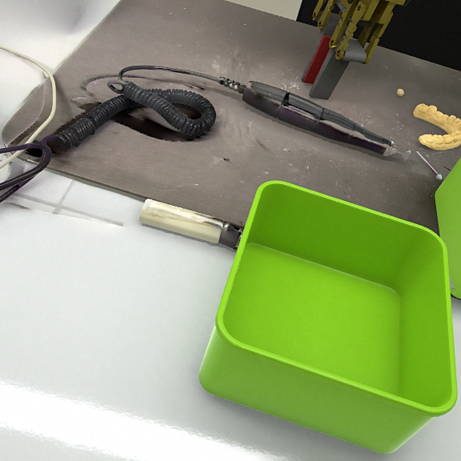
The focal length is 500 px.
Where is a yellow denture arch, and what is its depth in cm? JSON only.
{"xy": [454, 128], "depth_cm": 54.3}
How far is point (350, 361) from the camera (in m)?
0.335
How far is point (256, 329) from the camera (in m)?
0.339
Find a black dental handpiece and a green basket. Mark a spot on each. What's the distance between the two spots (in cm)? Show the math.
Black dental handpiece: pixel (307, 118), depth ~ 48.9 cm
Green basket: pixel (373, 322), depth ~ 36.0 cm
Difference in the image plane ~ 17.8 cm
Depth difference = 48.9 - 36.0 = 12.9 cm
Straight-line distance = sqrt(difference in the image plane**2 + depth difference**2) = sqrt(17.8**2 + 12.9**2) = 22.0 cm
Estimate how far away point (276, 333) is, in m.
0.339
